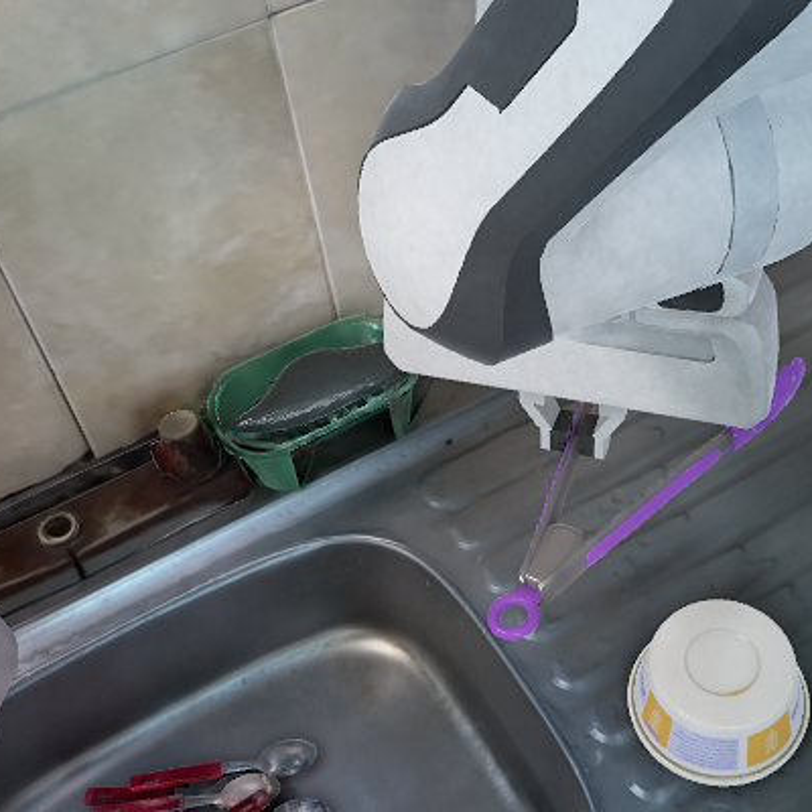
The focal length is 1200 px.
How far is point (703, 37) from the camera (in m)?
0.27
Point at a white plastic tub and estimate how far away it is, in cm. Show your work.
Location: (695, 679)
Opposite edges: (655, 631), (785, 761)
Apparent size = √((785 − 655)² + (761 − 631)²) = 184 px
Physical size ≈ 10.8 cm
Distance from the camera = focal length × physical size / apparent size = 1200 × 10.8 / 184 = 70.4 cm
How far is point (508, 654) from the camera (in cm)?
78.5
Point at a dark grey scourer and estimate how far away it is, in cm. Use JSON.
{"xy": [352, 376], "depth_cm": 84.2}
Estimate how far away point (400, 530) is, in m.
0.85
